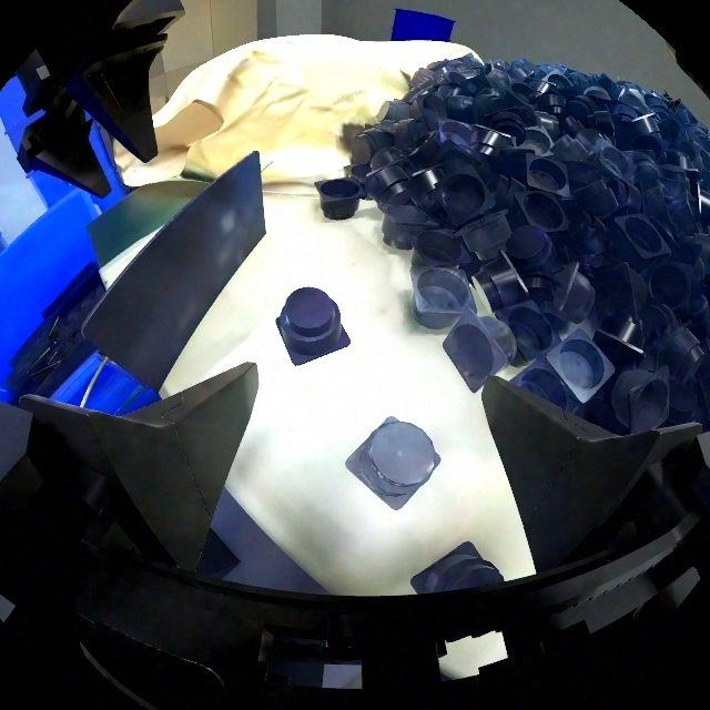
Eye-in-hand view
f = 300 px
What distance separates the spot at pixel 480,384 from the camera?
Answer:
18.6 cm
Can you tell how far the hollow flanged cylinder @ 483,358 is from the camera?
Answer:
20.1 cm
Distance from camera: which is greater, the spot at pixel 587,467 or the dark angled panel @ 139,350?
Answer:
The dark angled panel @ 139,350
